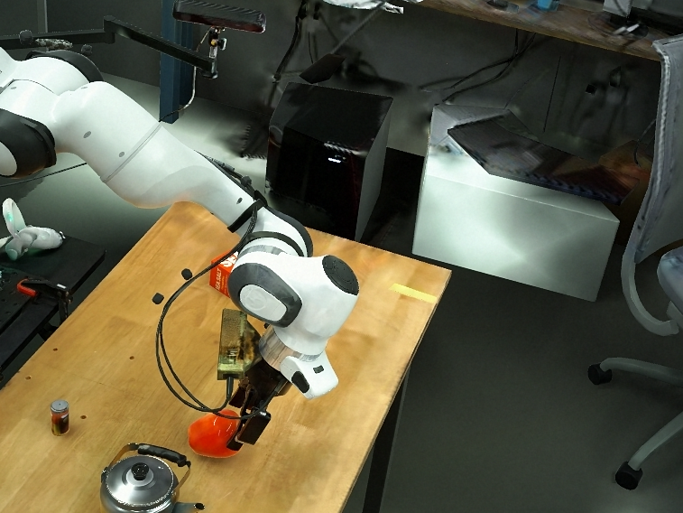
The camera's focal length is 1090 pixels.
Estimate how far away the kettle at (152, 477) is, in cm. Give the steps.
Actual span ≈ 12.5 cm
Edge pixels: (101, 477), (188, 477)
Span in the image = 188 - 101 = 87 px
Depth = focal length · actual span / span in the image = 1090 · 12.5 / 87 = 156.6 cm
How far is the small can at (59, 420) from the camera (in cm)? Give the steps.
Actual span ≈ 6.1 cm
Edge pixels: (59, 399), (59, 436)
Span in the image = 436 - 399 = 37 px
Depth = focal length · actual span / span in the image = 1090 · 6.1 / 37 = 179.7 cm
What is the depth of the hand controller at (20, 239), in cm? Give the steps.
Actual span ≈ 7.6 cm
Edge pixels: (8, 256), (31, 225)
Span in the image = √((31 - 8)² + (256 - 225)²) = 39 px
Depth = focal length · actual span / span in the image = 1090 · 7.6 / 39 = 212.4 cm
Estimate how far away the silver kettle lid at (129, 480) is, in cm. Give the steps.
Actual span ≈ 9.6 cm
Edge pixels: (105, 480), (173, 480)
Span in the image = 173 - 105 = 68 px
Depth = focal length · actual span / span in the image = 1090 · 9.6 / 68 = 153.9 cm
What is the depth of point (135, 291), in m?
2.033
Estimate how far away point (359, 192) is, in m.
3.369
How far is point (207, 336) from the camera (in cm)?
195.5
